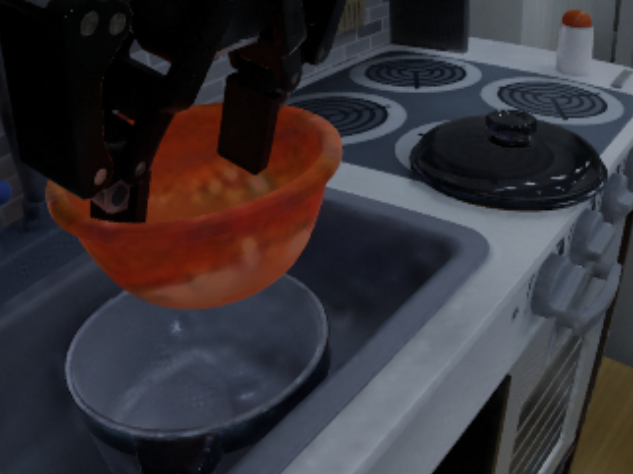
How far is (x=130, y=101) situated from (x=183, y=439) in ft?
0.432

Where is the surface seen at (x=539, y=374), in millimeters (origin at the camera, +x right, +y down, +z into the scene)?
(171, 102, 486)

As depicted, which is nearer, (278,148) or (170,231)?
(170,231)

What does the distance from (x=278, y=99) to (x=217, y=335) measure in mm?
167

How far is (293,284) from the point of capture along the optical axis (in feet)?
1.091

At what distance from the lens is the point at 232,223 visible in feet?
0.643

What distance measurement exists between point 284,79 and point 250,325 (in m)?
0.166

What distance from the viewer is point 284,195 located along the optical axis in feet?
0.667

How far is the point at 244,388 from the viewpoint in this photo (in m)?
0.351

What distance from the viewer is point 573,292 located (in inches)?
15.04

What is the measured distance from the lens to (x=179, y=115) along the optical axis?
0.281 m

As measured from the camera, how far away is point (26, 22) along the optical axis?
0.142 meters

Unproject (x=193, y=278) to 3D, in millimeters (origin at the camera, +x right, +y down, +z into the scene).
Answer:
(-39, 13, 211)

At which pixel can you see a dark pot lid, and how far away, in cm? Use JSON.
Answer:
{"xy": [531, 176], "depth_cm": 35.5}

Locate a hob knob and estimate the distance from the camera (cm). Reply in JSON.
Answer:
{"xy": [557, 299], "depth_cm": 38.0}

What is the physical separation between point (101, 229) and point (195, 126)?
99mm

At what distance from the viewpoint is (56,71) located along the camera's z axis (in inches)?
5.76
